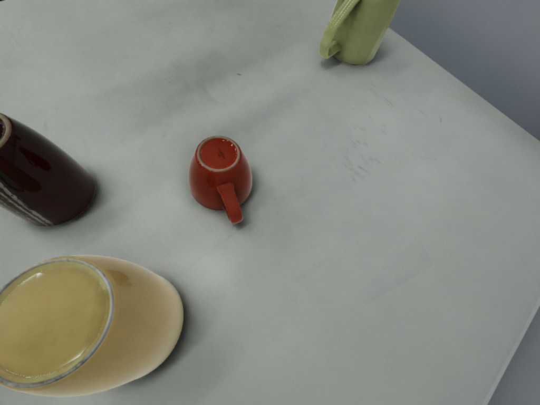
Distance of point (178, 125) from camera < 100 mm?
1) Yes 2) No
2
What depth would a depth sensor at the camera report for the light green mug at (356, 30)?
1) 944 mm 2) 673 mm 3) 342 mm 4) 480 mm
3
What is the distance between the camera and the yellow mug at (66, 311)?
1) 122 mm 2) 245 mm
1
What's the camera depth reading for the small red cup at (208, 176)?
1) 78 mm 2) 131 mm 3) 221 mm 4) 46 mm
3
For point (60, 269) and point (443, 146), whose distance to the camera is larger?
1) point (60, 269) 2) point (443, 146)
2
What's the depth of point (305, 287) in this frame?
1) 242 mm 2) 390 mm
1
